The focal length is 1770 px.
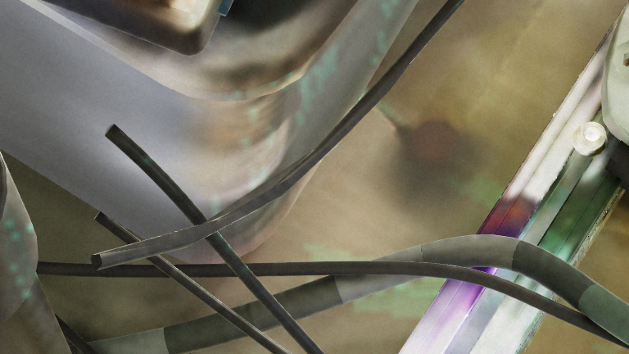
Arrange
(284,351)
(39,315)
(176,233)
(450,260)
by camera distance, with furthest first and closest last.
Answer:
(450,260)
(284,351)
(176,233)
(39,315)

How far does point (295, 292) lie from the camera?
27.69 inches

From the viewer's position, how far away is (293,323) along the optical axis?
63.4 centimetres

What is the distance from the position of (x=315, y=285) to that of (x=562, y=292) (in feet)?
0.319

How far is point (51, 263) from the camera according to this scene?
2.388 feet

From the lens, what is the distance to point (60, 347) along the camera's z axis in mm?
522

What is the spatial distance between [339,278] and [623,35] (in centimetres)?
15.3

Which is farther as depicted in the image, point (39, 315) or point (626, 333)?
point (626, 333)

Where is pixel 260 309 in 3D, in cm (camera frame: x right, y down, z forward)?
(-2.2, 5.3, 70.4)

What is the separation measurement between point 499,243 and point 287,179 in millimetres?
141

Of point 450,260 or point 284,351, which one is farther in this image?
point 450,260

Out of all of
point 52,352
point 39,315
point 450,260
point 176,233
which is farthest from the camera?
point 450,260

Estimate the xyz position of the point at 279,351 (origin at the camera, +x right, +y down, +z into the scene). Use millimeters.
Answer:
(-12, 61, 622)

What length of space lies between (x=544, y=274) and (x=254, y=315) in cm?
11.5

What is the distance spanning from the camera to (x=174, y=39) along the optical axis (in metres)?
0.530

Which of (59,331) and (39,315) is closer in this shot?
(39,315)

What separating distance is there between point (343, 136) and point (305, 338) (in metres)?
0.083

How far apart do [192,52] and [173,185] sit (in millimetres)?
53

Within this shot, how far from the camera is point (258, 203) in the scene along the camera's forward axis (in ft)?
1.890

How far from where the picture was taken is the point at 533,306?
2.233 feet

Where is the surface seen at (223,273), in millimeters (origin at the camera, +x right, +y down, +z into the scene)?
(-36, 39, 710)

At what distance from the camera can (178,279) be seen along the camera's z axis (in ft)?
2.024

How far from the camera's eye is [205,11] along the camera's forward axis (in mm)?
520
